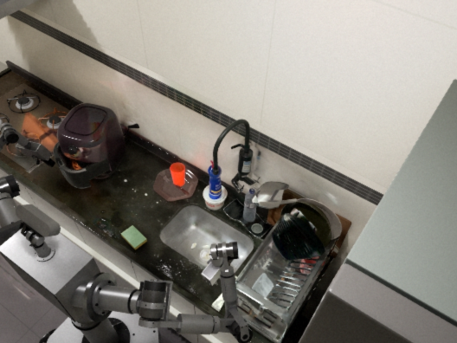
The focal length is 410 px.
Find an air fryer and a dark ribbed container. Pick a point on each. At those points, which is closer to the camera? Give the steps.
Air fryer: at (99, 134), depth ≈ 195.5 cm
Dark ribbed container: at (286, 236), depth ≈ 161.8 cm
Depths: 161.8 < 195.5
Closer: dark ribbed container
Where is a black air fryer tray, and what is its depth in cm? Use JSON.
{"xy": [80, 176], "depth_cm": 200.1}
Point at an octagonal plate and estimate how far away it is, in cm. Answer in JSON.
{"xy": [167, 192], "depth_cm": 211.0}
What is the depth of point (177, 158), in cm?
216.9
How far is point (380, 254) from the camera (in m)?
0.740
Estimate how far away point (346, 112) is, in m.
1.351
